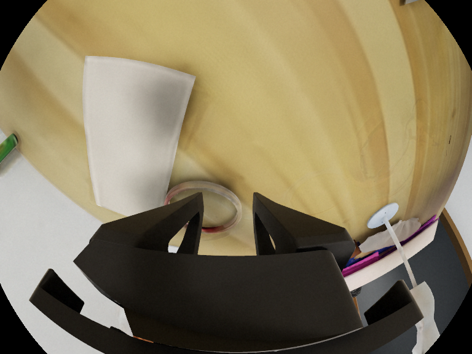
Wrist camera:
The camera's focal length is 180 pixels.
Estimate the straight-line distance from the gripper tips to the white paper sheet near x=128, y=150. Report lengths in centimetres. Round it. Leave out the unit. 9
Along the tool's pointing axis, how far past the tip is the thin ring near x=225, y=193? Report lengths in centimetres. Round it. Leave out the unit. 3
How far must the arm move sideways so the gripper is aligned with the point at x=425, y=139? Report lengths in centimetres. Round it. right: 23
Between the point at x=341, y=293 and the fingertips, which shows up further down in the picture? The point at x=341, y=293.
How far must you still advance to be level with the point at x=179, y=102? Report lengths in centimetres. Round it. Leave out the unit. 2
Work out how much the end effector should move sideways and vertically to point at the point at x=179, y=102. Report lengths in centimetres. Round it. left: 3 and up: 6
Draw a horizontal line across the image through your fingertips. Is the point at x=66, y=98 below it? No.
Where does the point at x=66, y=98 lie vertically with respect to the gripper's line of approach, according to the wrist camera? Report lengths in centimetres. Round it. up: 9
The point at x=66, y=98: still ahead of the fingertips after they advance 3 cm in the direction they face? No.
